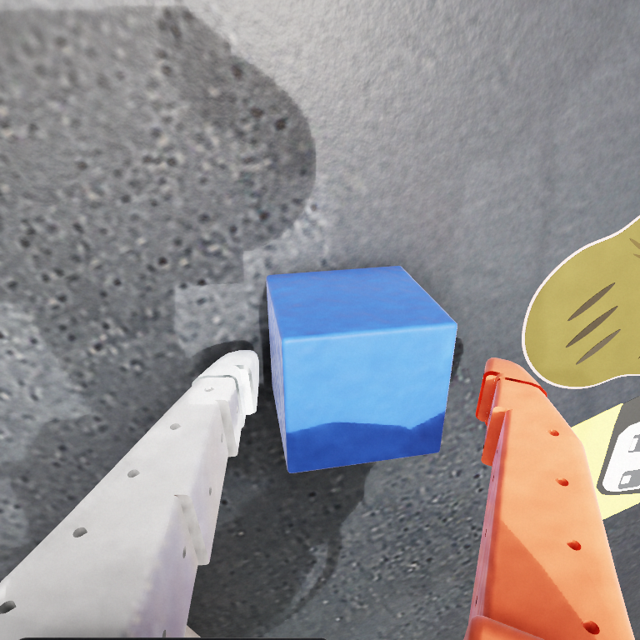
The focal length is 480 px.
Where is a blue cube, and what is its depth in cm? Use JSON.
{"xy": [371, 369], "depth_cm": 8.1}
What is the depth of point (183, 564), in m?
0.066
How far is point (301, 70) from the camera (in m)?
0.086
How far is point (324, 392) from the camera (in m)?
0.082
